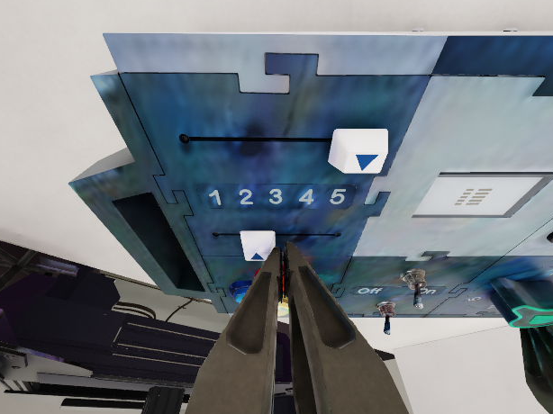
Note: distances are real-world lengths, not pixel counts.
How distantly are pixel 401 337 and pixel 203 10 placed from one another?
69.0 cm

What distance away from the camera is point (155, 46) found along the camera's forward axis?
0.204 feet

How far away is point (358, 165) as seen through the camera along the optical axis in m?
0.071

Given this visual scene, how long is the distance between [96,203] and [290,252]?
0.336 feet

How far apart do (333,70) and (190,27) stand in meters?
0.106

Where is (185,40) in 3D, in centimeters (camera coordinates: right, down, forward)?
(-2.7, -4.9, 6.1)

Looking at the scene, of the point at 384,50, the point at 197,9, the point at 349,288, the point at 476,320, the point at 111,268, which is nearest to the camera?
the point at 384,50

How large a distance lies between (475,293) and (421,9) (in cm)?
21.1

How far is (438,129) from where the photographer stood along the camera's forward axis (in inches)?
3.10

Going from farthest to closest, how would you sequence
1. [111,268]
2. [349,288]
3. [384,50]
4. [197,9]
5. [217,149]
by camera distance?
[111,268] → [349,288] → [197,9] → [217,149] → [384,50]

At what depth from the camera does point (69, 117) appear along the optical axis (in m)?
0.154

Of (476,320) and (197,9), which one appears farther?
(476,320)

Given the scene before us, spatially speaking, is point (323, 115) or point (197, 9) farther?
point (197, 9)

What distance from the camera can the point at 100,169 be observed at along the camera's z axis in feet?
0.316

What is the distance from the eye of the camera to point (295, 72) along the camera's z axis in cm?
6.7

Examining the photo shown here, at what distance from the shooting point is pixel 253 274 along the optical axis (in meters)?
0.151

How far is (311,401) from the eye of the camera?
77 millimetres

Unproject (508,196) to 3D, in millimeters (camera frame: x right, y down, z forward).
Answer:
(117, -5, 103)

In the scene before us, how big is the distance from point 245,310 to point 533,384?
0.877 feet

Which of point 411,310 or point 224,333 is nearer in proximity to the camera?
point 224,333

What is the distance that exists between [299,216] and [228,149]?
5.0 cm

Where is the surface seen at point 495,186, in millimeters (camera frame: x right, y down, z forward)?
(106, -9, 99)

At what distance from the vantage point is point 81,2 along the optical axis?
114mm
